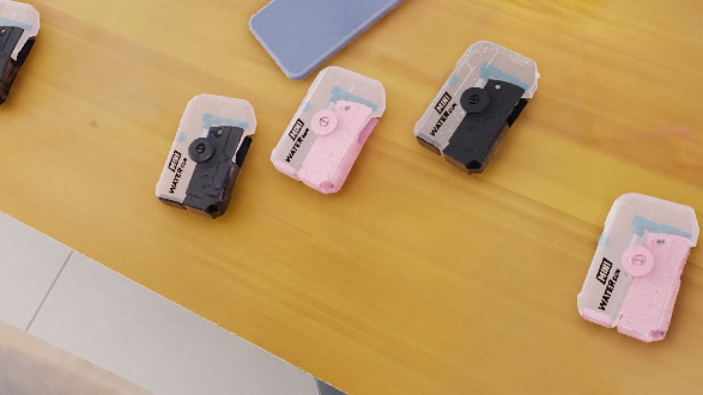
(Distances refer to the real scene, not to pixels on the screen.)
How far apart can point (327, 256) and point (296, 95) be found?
5.45 inches

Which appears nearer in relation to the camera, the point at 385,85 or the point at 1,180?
the point at 385,85

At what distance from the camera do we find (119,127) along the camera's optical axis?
0.918m

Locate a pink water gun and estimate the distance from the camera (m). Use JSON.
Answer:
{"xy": [334, 115], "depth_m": 0.841}

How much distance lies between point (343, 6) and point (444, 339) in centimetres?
28.1

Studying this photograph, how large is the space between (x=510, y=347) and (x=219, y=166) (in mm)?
257

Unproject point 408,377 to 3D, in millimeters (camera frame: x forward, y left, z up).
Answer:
(793, -40, -127)

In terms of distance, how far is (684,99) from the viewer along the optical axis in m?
0.810

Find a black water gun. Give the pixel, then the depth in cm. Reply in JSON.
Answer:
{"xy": [212, 180], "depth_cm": 85.2}

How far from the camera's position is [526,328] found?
78.4cm

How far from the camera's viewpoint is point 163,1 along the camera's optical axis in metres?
0.949

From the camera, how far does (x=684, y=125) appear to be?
80.4 cm

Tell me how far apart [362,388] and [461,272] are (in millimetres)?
109

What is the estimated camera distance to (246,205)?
34.13 inches

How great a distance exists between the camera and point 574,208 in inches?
31.63

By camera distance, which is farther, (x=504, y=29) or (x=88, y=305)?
(x=88, y=305)

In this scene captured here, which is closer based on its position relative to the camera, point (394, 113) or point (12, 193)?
point (394, 113)

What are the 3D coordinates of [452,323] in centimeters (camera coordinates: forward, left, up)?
(79.8, -7.1, -8.9)

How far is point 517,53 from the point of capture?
0.853 metres
